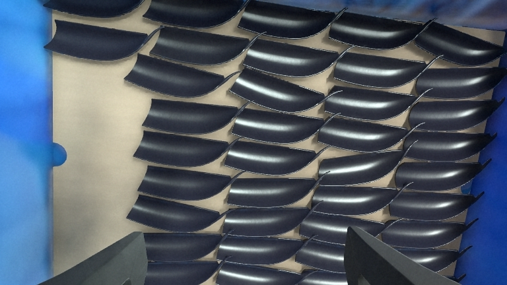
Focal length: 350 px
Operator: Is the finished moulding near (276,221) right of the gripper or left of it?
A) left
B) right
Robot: B)
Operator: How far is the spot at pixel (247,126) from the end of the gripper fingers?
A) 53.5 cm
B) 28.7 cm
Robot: B)
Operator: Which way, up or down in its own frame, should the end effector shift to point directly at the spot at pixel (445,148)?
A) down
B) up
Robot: A)
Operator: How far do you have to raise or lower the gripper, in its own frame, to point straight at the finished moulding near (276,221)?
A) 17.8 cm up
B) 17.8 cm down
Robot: B)
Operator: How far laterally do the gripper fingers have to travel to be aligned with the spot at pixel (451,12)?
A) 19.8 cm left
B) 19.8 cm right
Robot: B)
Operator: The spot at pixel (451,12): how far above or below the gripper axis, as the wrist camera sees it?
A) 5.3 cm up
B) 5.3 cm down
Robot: A)
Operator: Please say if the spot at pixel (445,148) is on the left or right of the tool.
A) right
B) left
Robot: A)
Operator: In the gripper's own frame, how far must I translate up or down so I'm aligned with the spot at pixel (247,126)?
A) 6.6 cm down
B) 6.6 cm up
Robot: A)
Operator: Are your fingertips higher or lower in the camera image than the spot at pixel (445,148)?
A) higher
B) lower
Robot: B)
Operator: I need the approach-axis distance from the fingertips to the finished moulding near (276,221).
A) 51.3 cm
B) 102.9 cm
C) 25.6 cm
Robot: C)
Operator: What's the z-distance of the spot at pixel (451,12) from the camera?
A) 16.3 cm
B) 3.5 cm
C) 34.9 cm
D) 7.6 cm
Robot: C)
